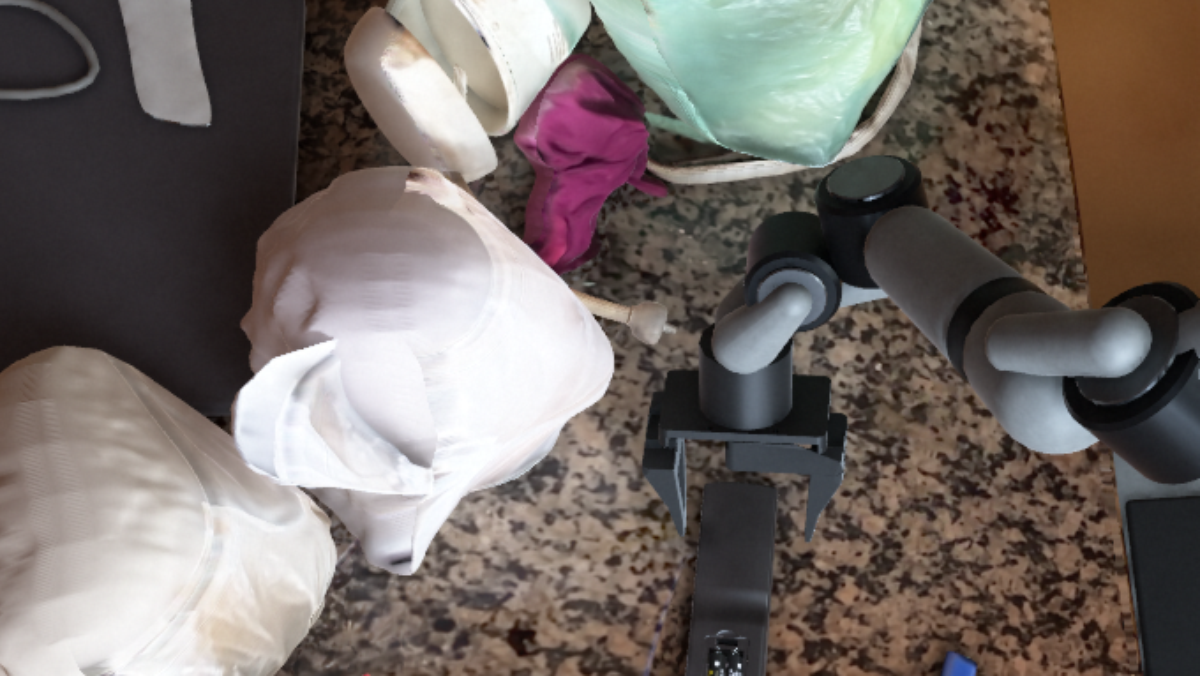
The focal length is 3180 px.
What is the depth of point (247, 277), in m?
2.115
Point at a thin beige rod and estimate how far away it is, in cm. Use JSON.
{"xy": [641, 322], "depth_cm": 205.3}
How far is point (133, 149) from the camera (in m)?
2.164
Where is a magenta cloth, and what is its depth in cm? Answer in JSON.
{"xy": [585, 138], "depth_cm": 210.0}
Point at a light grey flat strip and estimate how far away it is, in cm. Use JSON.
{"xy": [147, 18], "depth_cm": 220.1}
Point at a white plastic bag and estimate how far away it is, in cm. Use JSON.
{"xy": [367, 336], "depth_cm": 191.2}
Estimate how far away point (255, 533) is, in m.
1.921
